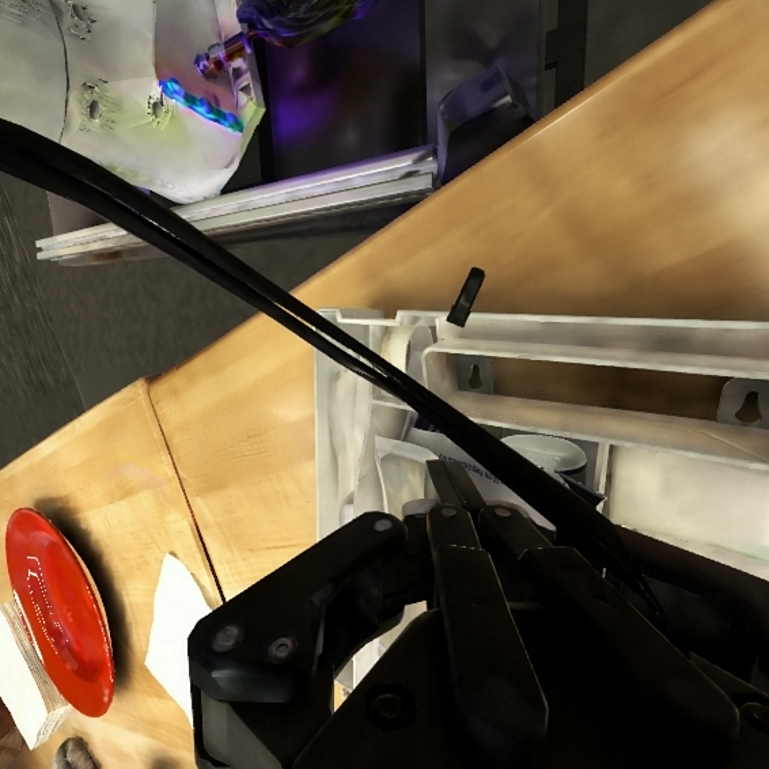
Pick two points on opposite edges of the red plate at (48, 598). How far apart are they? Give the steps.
Real size ≈ 25.4 cm
Opposite edges: (27, 507), (97, 717)
Size in the image = √((97 − 27)² + (717 − 507)²) = 221 px
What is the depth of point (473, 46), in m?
0.308
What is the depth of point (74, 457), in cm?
47.1
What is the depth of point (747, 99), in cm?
14.0
